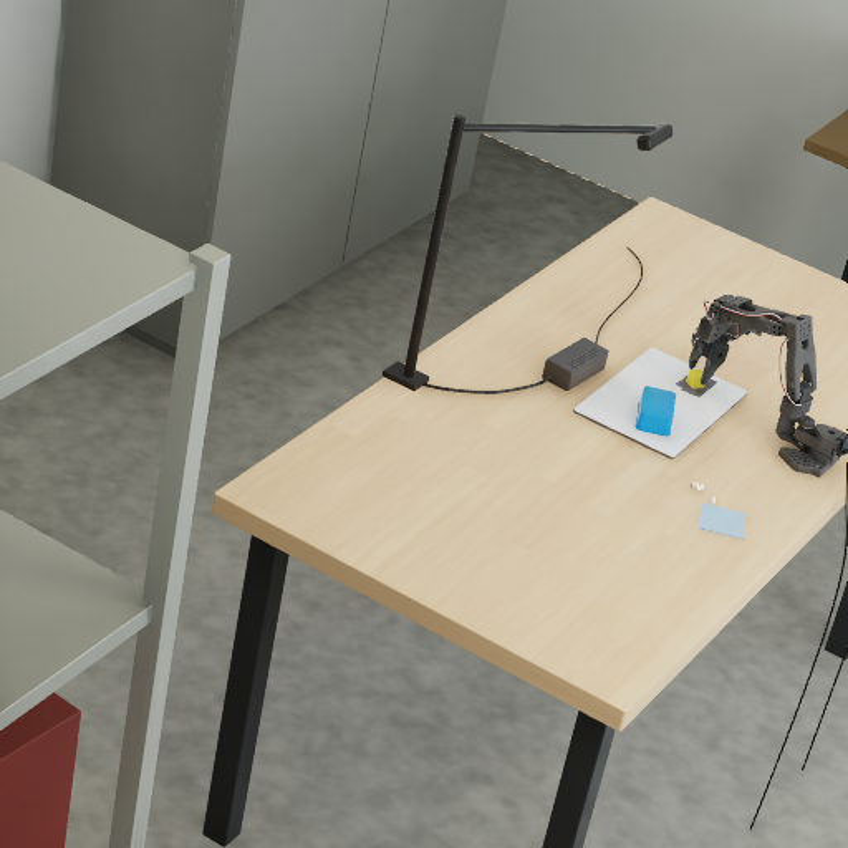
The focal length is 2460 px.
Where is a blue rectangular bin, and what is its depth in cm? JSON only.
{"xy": [656, 408], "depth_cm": 425.4}
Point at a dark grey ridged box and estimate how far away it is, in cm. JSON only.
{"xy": [570, 361], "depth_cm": 433.3}
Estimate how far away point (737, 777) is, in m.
4.707
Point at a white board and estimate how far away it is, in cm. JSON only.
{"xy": [656, 365], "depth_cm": 444.7}
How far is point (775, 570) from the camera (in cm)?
402.7
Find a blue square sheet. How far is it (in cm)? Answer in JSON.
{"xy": [706, 522], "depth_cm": 405.6}
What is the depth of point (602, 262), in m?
4.751
